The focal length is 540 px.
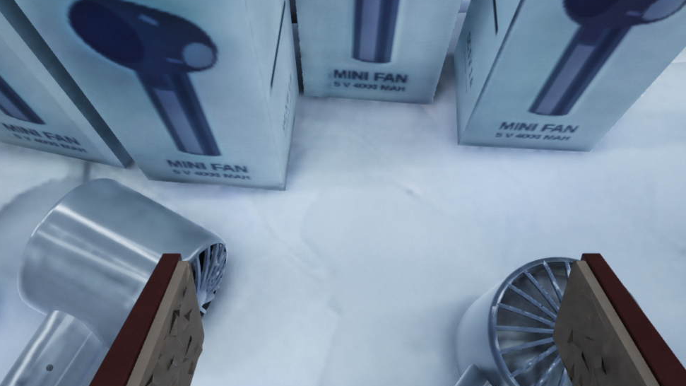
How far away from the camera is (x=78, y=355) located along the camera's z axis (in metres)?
0.198

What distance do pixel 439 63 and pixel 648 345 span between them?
0.628 feet

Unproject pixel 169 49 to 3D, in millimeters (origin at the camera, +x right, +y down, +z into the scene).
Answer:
(-56, -46, 172)

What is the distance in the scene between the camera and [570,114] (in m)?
0.249

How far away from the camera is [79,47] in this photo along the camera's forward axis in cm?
17.5

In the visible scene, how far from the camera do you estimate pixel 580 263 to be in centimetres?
10.6

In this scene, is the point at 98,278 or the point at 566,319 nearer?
the point at 566,319

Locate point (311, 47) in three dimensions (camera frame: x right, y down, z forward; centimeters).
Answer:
(-1.5, -6.9, 25.5)

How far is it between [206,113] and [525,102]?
0.458 ft

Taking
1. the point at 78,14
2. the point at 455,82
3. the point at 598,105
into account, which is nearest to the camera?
the point at 78,14

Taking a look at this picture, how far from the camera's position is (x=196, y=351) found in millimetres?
111

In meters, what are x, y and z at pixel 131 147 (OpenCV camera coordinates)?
(-0.093, -0.020, 0.238)

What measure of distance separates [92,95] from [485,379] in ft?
0.591

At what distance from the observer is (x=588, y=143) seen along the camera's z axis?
0.273 m

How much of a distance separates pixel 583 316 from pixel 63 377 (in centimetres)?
17.9

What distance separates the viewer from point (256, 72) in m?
0.180

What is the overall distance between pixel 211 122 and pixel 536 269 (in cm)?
13.7

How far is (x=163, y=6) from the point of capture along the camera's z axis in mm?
155

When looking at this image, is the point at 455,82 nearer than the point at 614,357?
No

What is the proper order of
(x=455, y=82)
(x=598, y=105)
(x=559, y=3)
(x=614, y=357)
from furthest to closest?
(x=455, y=82)
(x=598, y=105)
(x=559, y=3)
(x=614, y=357)

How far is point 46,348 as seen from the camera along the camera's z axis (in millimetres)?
196

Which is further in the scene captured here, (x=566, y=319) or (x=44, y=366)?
(x=44, y=366)
